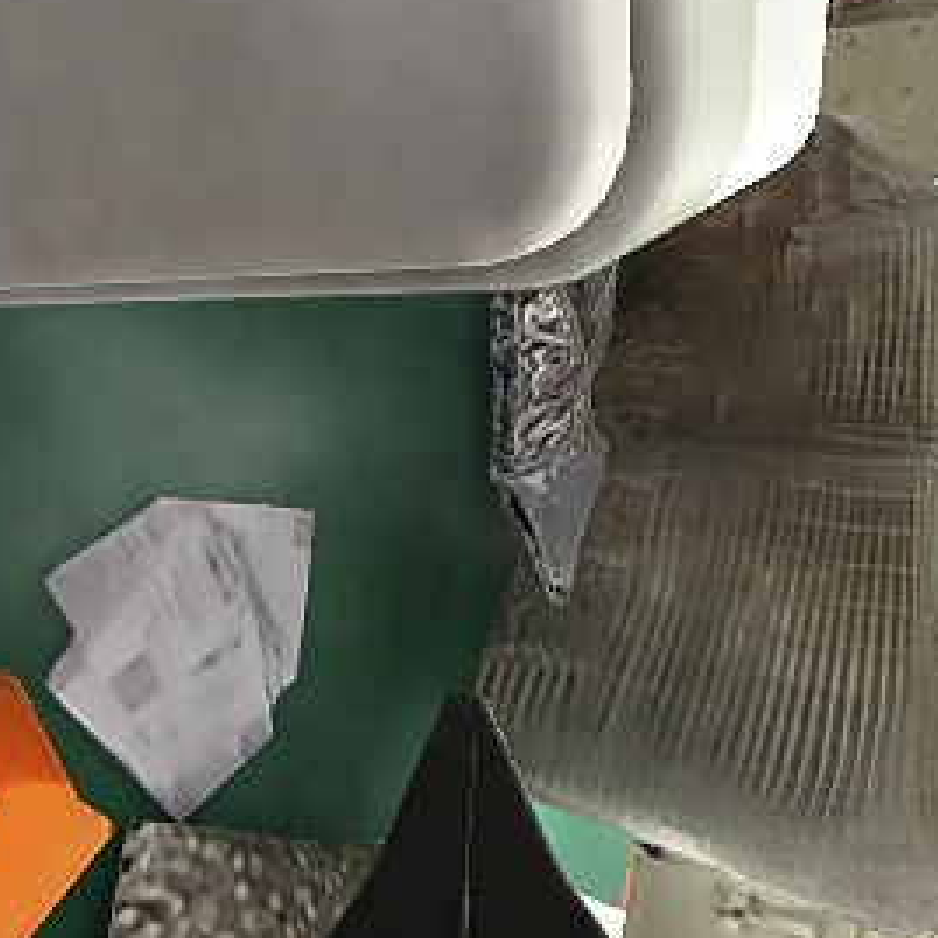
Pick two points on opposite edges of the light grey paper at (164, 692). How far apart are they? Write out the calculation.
Real span ≈ 10.6 cm
Endpoints: (155, 801), (182, 500)
Apparent span = √((182 − 155)² + (801 − 500)²) = 302 px
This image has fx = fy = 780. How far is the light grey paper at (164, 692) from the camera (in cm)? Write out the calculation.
Distance from the camera = focal length × real span ÷ apparent span = 780 × 10.6 ÷ 302 = 27.4 cm
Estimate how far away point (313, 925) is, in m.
0.312
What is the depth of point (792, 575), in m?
0.519
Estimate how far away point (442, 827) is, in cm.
6.7
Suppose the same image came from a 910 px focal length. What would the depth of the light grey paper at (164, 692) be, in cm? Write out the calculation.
Distance from the camera = focal length × real span ÷ apparent span = 910 × 10.6 ÷ 302 = 31.9 cm
